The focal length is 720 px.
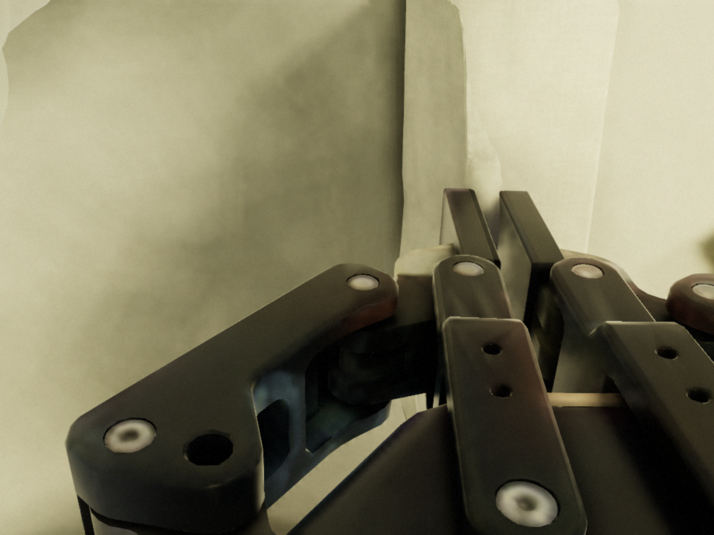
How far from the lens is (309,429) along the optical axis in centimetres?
12.1

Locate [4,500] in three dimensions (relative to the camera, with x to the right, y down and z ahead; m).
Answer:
(-0.146, 0.096, 0.295)

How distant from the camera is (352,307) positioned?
0.370 ft

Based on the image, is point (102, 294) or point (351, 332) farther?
point (102, 294)

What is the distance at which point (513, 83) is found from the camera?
0.746 feet

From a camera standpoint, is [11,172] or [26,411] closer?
[11,172]

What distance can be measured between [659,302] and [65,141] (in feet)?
0.61

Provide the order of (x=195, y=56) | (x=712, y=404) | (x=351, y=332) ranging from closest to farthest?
(x=712, y=404) < (x=351, y=332) < (x=195, y=56)

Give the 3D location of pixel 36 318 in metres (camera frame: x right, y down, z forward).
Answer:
(-0.116, 0.018, 0.259)

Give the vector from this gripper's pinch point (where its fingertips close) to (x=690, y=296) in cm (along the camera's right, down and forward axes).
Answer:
(2.5, 1.3, -5.2)

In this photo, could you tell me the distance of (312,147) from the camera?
23.6 centimetres

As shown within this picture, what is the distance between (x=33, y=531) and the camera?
0.30 m

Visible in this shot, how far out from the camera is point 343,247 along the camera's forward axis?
9.90 inches

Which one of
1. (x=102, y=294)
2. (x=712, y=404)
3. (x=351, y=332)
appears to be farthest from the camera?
(x=102, y=294)

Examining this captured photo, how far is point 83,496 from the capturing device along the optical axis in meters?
0.09

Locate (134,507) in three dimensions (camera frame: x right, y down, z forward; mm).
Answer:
(-26, 27, 82)

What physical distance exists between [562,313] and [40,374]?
0.22m

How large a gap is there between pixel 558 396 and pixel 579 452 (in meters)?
0.01

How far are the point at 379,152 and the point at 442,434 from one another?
15.7 cm

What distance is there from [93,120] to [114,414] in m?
0.16

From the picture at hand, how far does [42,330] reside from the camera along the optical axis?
26.2 centimetres

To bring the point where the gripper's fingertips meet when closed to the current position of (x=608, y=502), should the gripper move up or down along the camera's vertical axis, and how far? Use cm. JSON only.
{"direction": "down", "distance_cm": 3.5}

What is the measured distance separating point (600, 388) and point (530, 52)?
146 millimetres

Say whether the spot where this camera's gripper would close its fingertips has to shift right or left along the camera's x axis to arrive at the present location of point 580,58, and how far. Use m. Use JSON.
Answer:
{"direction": "right", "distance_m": 0.040}

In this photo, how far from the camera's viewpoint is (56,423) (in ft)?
0.92

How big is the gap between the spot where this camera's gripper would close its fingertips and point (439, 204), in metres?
0.04

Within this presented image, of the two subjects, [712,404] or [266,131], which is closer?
[712,404]
